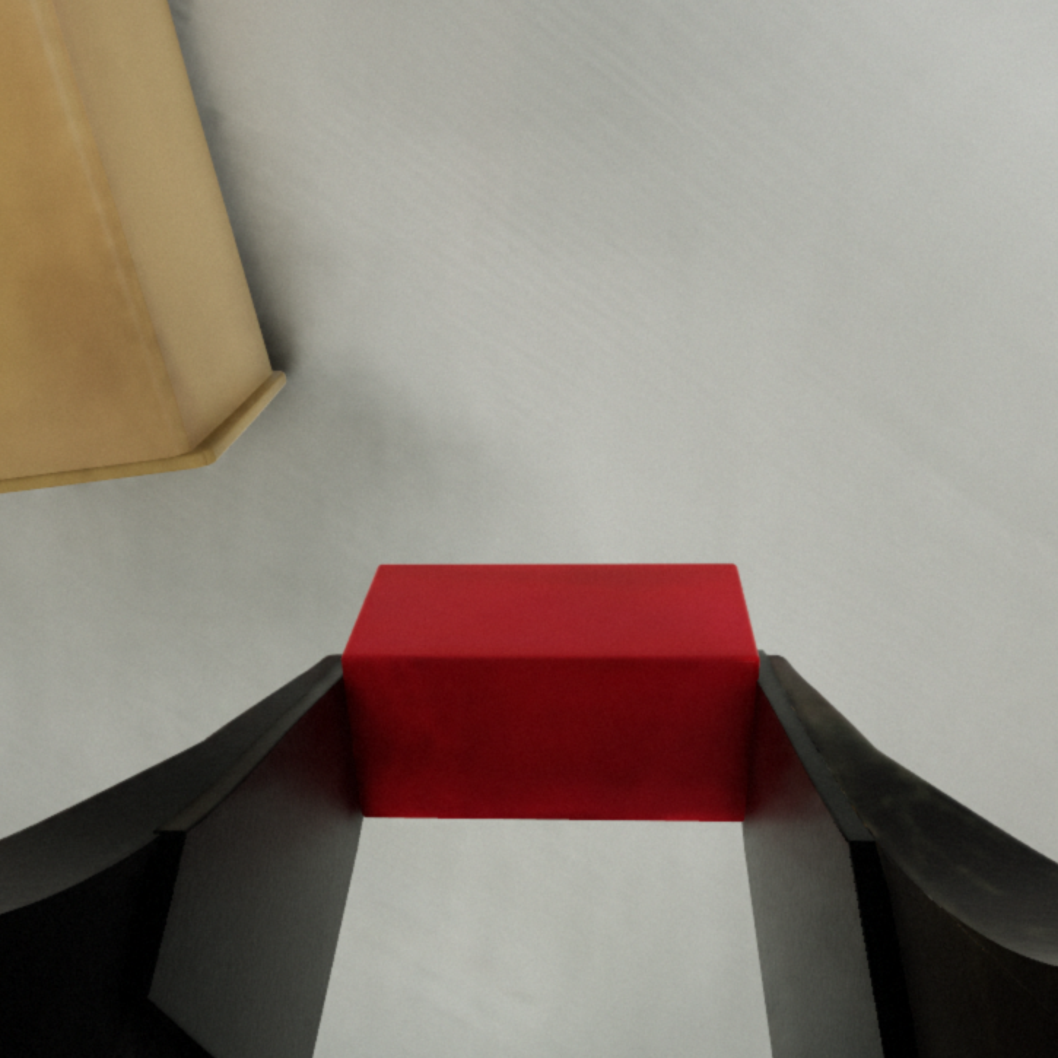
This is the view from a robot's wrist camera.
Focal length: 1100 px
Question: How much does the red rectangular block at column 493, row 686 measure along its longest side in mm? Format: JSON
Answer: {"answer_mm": 49}

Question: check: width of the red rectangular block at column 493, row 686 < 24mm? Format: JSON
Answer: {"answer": false}

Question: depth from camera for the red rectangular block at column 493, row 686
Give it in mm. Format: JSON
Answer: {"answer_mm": 132}

